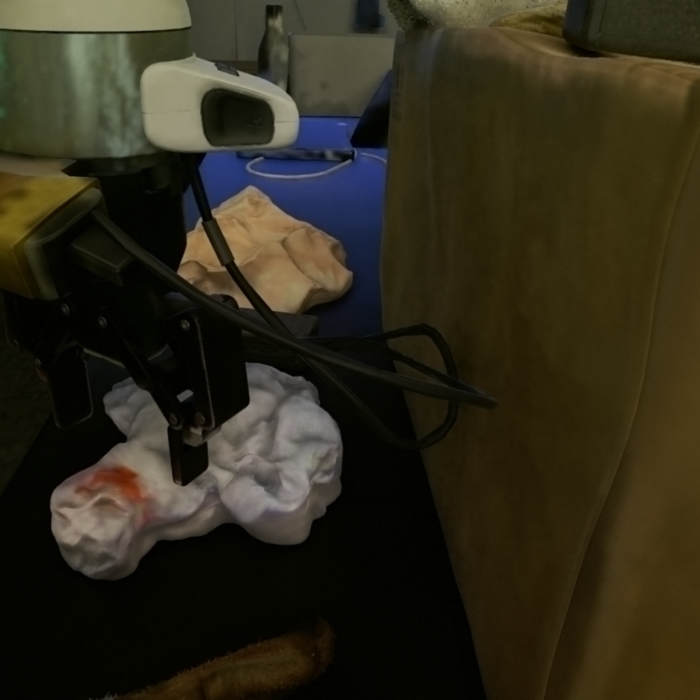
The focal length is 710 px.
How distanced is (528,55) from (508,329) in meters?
0.106

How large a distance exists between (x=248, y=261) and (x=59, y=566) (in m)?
0.351

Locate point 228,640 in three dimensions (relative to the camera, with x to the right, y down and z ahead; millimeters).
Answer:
(-59, 142, 347)

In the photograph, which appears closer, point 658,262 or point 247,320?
point 658,262

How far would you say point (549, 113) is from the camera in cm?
24.0

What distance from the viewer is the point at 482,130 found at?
0.326m

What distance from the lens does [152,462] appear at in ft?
1.252

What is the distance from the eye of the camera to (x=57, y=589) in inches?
14.67

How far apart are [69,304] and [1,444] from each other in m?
1.604

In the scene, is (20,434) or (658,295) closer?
(658,295)

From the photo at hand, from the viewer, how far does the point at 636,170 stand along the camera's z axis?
186 mm

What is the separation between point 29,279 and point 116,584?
215 millimetres

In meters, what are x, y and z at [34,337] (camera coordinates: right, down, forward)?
(-0.173, -0.007, 0.389)

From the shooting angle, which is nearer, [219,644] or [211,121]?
[211,121]

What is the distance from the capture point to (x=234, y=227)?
0.732 metres

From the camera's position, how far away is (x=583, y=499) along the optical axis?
0.227 metres

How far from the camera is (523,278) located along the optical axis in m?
0.275
